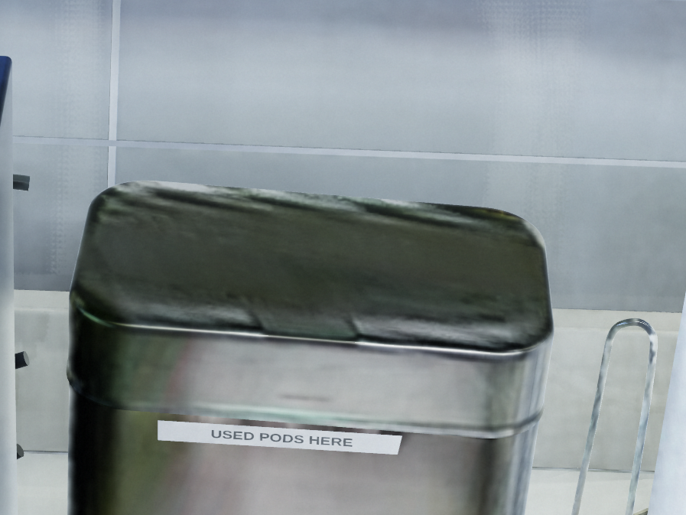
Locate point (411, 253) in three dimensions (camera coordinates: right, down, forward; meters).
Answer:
(0.035, -0.002, 1.096)

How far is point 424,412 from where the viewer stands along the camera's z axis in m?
1.05

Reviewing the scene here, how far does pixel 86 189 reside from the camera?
47.47 inches

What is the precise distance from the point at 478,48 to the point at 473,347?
0.21 meters

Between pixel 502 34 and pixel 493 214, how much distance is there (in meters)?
0.10

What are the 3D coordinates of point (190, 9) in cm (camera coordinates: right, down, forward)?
(-8.0, -13.1, 114.9)

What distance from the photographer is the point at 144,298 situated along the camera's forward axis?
104.4 centimetres

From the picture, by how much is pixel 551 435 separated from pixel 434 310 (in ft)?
0.85

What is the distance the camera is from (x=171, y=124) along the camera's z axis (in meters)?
1.19

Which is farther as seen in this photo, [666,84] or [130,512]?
[666,84]

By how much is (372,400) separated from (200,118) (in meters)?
0.22

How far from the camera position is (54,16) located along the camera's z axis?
1.15m

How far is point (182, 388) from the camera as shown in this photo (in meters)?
1.04

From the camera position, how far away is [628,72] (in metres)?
1.18

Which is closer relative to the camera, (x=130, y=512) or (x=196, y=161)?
(x=130, y=512)

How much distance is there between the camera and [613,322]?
49.54 inches

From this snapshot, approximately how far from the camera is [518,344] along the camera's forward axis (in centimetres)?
103.7

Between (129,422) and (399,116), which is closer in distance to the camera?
(129,422)

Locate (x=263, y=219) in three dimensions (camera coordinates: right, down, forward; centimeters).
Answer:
(-4.1, -2.0, 111.2)

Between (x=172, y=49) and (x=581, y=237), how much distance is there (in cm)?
25.9

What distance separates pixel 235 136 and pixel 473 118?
13.0 cm
